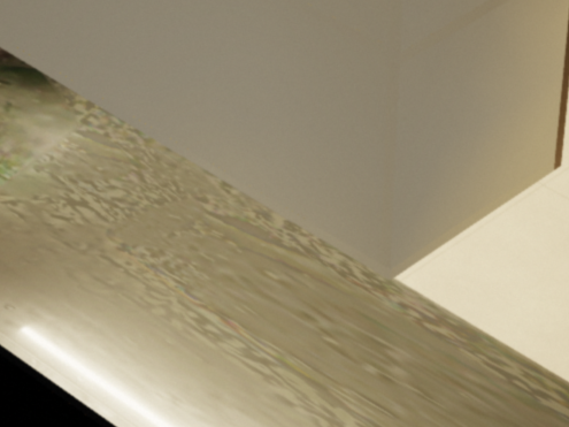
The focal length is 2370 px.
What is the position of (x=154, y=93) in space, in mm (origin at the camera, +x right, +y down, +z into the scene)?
(-175, -161, 3196)

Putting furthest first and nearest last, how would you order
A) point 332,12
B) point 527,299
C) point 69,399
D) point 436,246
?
point 527,299 > point 69,399 > point 436,246 > point 332,12

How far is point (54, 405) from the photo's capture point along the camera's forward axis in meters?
3.802

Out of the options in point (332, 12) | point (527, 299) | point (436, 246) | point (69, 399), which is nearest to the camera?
point (332, 12)

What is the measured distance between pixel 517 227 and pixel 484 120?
2.478 m

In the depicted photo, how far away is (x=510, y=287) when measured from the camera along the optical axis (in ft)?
17.353

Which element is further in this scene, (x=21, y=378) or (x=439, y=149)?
(x=21, y=378)

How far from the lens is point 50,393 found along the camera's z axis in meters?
3.794

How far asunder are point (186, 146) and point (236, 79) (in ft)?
0.595

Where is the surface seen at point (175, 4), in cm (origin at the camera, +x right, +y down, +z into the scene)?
(-14.2, -27.1, 307.3)

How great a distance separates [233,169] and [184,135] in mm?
95

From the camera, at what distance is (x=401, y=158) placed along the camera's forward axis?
2900mm

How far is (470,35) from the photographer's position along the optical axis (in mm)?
2893

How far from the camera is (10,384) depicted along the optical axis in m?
3.877

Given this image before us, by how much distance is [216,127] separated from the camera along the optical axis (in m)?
3.128

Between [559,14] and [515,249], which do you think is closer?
[559,14]

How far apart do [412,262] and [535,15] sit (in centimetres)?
35.0

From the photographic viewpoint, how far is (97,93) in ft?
10.813

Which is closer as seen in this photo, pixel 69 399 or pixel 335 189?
pixel 335 189

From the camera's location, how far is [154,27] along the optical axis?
312.8cm

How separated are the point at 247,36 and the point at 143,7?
200 mm

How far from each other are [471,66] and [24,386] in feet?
3.996

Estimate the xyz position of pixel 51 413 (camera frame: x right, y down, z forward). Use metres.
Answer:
(-0.377, 0.323, 3.822)
